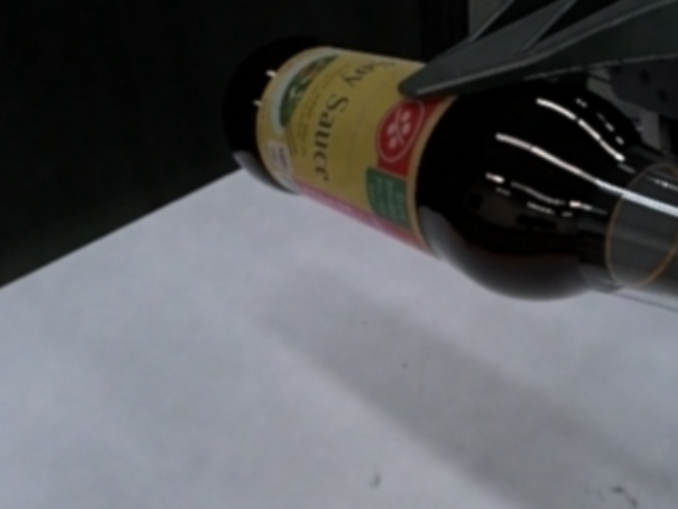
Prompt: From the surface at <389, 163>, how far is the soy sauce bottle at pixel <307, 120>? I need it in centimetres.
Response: 4.9

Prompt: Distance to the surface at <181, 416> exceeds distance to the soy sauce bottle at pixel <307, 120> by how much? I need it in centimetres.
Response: 19.1

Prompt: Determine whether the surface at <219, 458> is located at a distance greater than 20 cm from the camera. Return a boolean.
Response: true

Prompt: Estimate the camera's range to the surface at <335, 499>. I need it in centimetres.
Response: 40.5

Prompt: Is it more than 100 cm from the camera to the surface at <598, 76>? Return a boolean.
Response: false

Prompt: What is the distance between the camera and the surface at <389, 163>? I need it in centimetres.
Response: 23.7

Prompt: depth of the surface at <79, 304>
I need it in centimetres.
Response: 56.2

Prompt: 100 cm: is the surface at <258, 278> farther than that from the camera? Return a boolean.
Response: false

